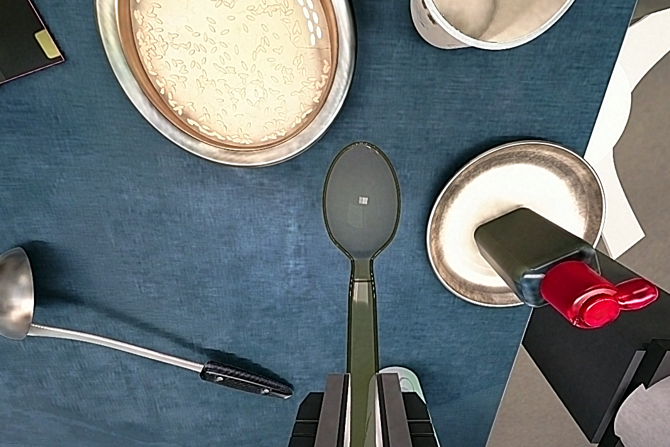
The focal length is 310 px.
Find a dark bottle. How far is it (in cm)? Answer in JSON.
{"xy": [543, 246], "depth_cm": 18.7}
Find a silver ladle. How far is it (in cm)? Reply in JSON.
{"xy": [9, 290], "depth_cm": 21.4}
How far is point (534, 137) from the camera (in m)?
0.225
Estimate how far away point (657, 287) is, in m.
0.423
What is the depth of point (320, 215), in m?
0.242
